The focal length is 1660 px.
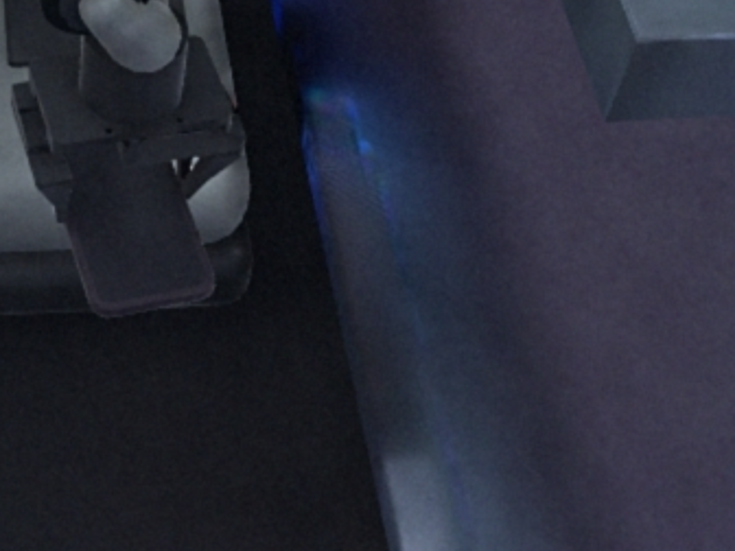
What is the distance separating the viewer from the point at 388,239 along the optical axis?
4.034 feet

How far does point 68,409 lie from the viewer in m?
1.351

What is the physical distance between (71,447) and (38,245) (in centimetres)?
17.0

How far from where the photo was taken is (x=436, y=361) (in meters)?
1.170

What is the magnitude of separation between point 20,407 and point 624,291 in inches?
19.45

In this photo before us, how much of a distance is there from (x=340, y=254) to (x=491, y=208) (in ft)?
0.423

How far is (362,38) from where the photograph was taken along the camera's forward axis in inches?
53.28

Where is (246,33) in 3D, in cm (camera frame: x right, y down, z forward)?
(-12.1, -24.1, 164.6)

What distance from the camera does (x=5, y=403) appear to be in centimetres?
134.5

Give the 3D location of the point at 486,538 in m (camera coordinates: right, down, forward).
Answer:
(0.077, 0.172, 1.090)

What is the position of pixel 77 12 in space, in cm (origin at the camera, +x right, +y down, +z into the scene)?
(-14.3, -13.0, 81.1)

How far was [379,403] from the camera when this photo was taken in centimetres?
114.1

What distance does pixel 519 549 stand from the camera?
1.090 m

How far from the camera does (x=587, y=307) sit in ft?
4.007

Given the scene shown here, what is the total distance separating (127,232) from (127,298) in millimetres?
48

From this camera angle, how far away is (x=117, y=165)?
0.999 metres

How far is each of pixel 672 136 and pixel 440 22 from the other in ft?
0.690
